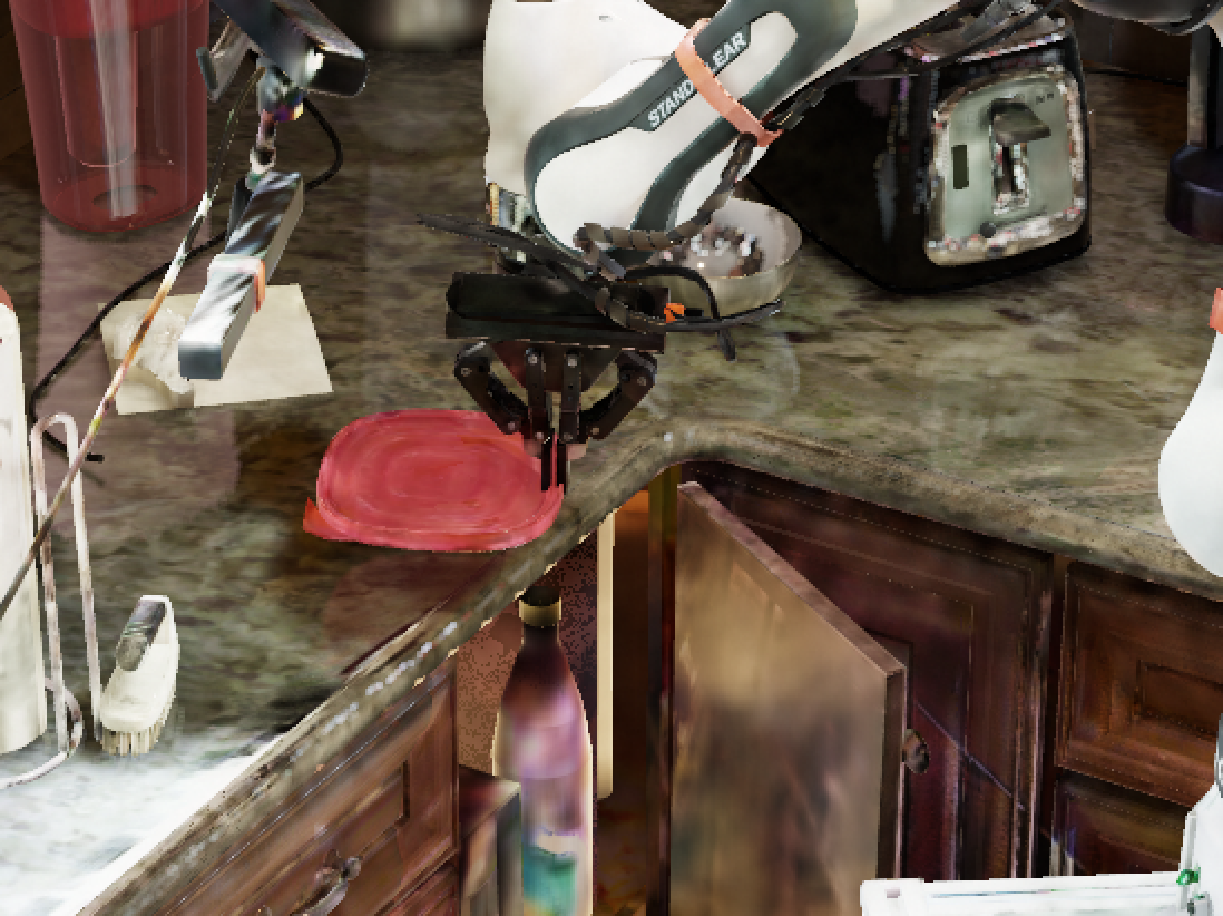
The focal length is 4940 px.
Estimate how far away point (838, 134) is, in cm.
347.2
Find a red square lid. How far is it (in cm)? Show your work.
Position in the image: (415, 491)
Edges: (319, 473), (563, 487)
Size in pixels = √((563 - 319)² + (487 - 473)²) = 244 px
True size ≈ 15.8 cm
Distance = focal length · true size / size in pixels = 4940 · 15.8 / 244 = 319.9 cm
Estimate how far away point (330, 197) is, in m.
3.62
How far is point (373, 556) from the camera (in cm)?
318.8
